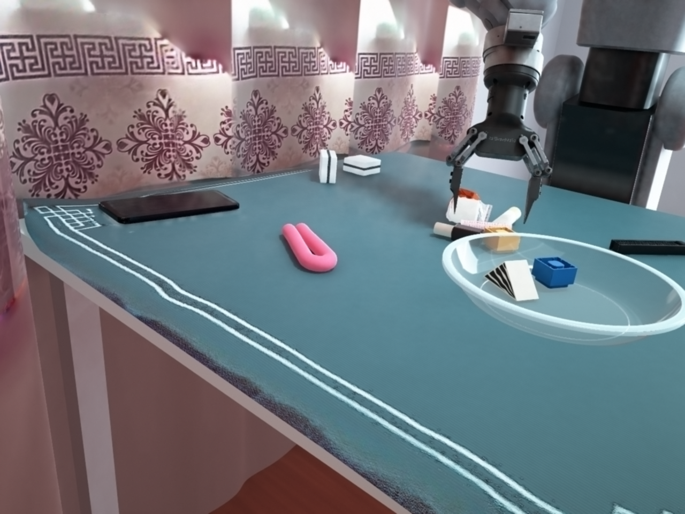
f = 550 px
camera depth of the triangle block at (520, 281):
560 millimeters
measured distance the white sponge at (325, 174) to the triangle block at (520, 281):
453 millimeters
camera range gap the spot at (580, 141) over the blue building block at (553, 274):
455 millimeters
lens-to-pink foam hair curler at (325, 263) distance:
579 millimeters
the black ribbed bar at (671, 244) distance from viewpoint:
729 millimeters
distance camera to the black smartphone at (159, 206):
717 millimeters
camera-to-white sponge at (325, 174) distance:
927 millimeters
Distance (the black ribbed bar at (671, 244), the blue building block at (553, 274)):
267 millimeters
